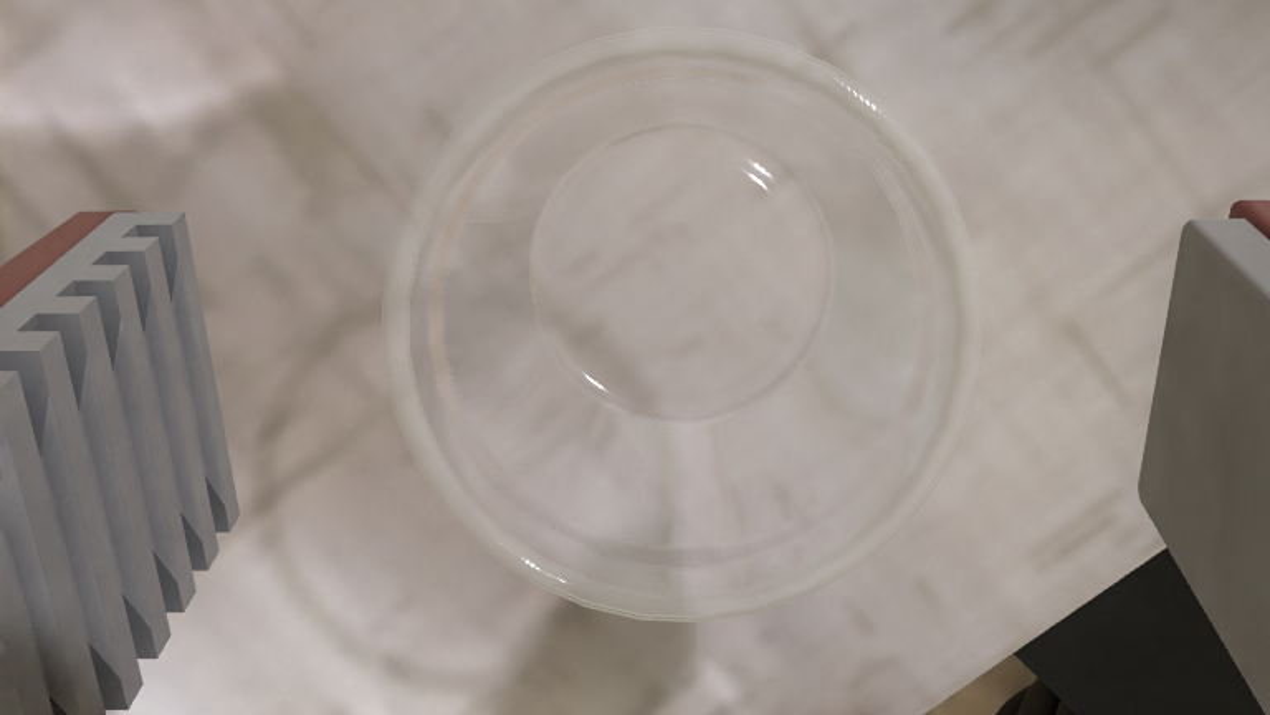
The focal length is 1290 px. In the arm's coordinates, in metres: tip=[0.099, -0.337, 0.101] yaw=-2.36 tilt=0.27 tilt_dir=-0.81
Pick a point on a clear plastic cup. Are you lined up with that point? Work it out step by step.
Clear plastic cup: at (617, 290)
Going straight down, the gripper lands at: (681, 258)
Error right in the image ≈ -0.006 m
Error up in the image ≈ -0.004 m
Image right, in the arm's axes = (cos(yaw), sin(yaw)) = (cos(-2.36), sin(-2.36)) = (-0.710, -0.704)
Image up, in the arm's axes = (-sin(yaw), cos(yaw)) = (0.704, -0.710)
Move = error right × image right + error up × image up = -0.006 × (-0.710, -0.704) + (-0.004) × (0.704, -0.710) = (0.001, 0.007) m
Goal = tip + move = (0.099, -0.337) + (0.001, 0.007) = (0.100, -0.330) m
Length of the move = √(0.001² + 0.007²) = 0.007 m
Lined up (within 0.02 m)? 0.007 < 0.02, so yes
